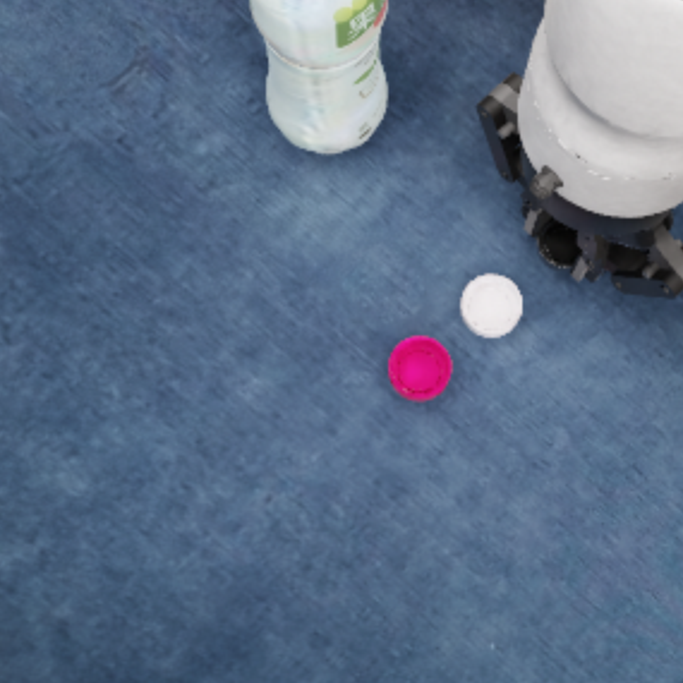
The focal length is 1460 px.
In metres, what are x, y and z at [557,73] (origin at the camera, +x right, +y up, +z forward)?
(0.078, 0.098, 0.525)

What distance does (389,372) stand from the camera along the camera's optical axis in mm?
759

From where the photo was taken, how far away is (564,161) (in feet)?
1.84

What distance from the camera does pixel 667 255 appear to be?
2.170ft

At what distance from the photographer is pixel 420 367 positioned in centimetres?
77.0

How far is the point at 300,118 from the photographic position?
2.492 ft

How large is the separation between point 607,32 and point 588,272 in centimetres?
30.1

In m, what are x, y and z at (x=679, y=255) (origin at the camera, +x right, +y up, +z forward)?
(0.156, 0.040, 0.663)

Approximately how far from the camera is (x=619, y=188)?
55.8 cm

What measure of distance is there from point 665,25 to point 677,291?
243mm

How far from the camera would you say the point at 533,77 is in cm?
55.1

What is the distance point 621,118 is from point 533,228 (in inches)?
10.19

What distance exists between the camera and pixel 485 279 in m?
0.78
